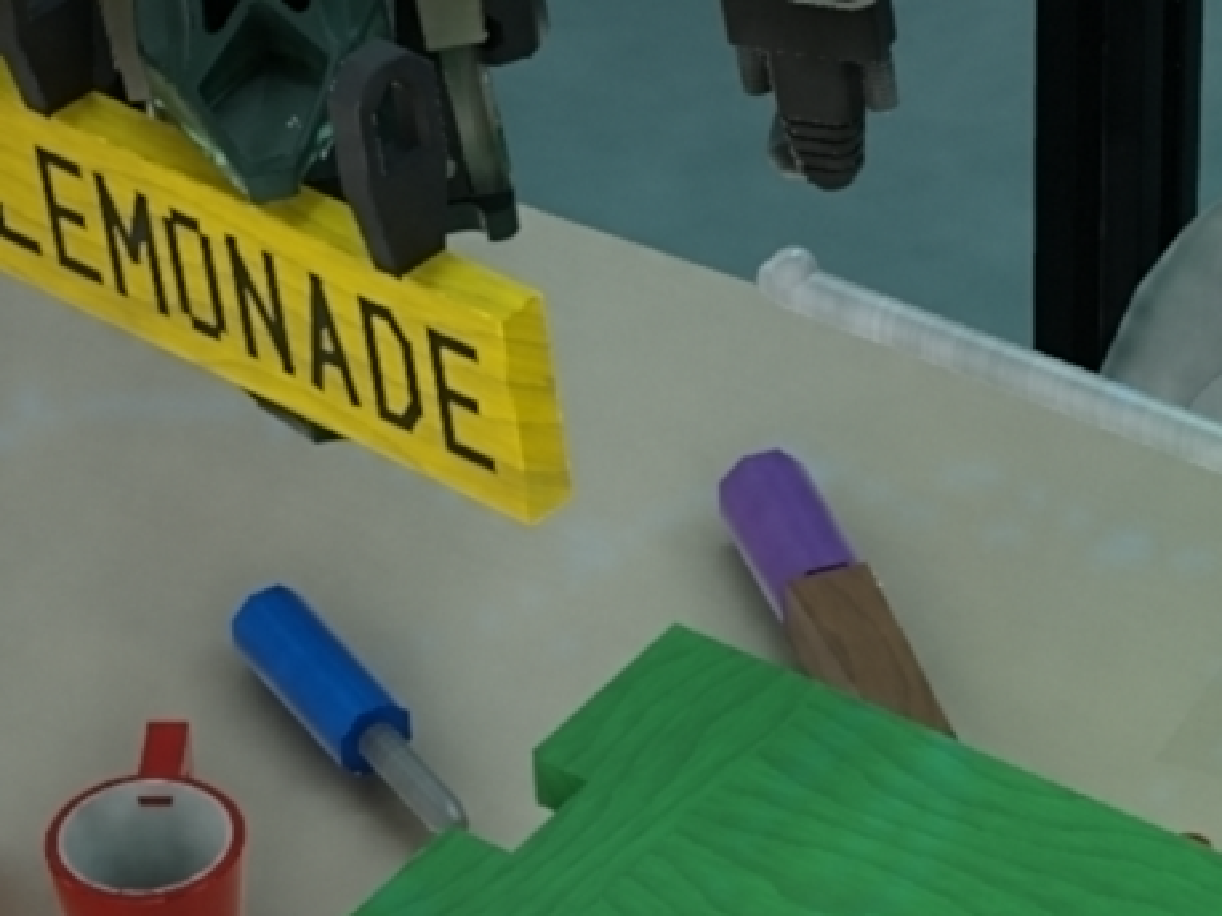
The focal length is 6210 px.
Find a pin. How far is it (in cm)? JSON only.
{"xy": [339, 701], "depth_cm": 91.2}
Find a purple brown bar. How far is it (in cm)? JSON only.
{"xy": [869, 645], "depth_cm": 92.0}
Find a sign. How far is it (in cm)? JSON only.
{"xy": [102, 227], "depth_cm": 73.2}
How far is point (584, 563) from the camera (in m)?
0.96
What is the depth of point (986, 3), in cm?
248.6
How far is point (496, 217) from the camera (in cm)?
80.0
